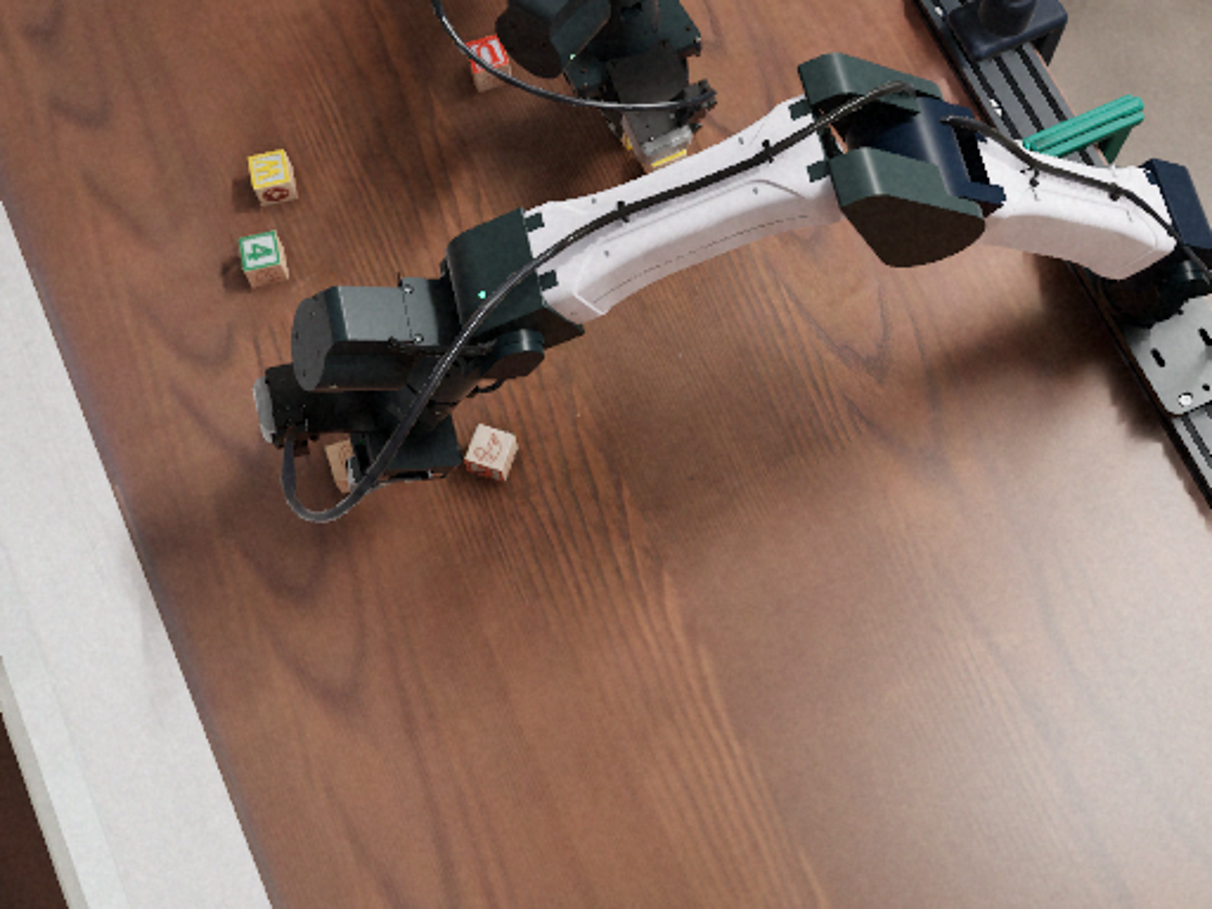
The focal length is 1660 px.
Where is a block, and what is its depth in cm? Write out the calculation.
Position in the image: (254, 254)
Endpoints: (258, 234), (269, 283)
Apparent size = √((269 - 258)² + (283 - 234)²) = 50 px
Physical size ≈ 3.9 cm
Distance = focal length · physical size / apparent size = 1660 · 3.9 / 50 = 129.5 cm
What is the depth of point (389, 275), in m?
1.303
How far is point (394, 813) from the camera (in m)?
1.173
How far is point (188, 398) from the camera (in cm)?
127.5
